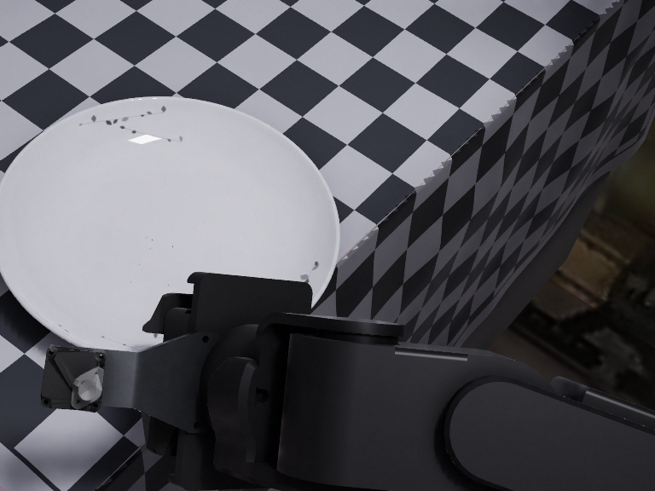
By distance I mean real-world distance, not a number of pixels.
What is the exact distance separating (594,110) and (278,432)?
25.97 inches

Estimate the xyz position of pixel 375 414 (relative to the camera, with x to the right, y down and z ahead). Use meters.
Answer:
(0.019, 0.068, 0.455)

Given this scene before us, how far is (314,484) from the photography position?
0.467m

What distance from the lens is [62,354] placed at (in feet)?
1.582

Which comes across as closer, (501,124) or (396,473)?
(396,473)

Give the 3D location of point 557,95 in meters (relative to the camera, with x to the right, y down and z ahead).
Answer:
(0.190, -0.125, 0.943)

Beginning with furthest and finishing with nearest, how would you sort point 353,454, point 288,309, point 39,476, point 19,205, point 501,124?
point 501,124 → point 19,205 → point 39,476 → point 288,309 → point 353,454

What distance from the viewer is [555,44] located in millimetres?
898

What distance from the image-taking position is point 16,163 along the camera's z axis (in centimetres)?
69.8

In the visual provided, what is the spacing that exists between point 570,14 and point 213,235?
38.4cm

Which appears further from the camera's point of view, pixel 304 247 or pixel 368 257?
pixel 368 257

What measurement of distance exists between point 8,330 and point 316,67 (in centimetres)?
31.1

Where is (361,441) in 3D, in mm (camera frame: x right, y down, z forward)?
(13, 78, 454)

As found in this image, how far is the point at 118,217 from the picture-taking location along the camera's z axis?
71.9cm

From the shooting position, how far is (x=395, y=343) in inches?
18.76

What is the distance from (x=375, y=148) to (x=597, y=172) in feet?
1.904

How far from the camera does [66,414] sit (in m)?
0.636

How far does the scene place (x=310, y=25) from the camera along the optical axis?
34.30 inches

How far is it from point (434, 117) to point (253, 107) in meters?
0.132

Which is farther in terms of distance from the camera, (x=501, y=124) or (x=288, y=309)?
(x=501, y=124)

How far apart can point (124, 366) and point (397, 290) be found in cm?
37.7

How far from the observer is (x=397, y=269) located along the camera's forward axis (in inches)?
32.79

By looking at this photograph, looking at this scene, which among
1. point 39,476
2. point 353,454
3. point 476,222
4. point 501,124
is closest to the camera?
point 353,454
